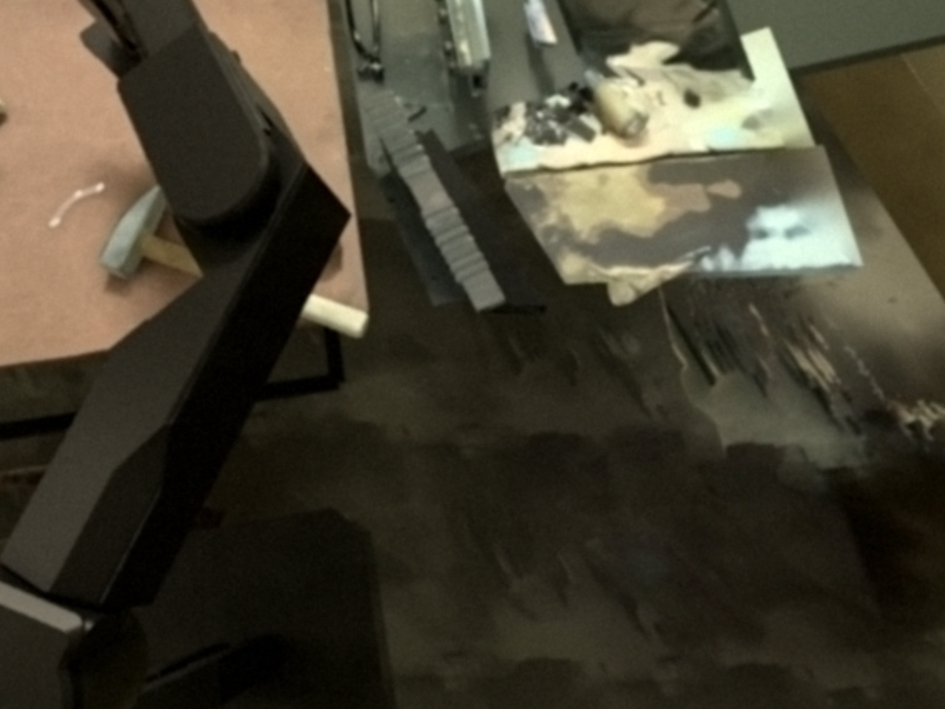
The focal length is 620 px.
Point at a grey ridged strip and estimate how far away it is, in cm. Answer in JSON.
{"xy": [417, 175], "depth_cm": 74.5}
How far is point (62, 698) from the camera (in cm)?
37.5
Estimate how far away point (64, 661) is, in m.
0.378
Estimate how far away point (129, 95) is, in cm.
44.5
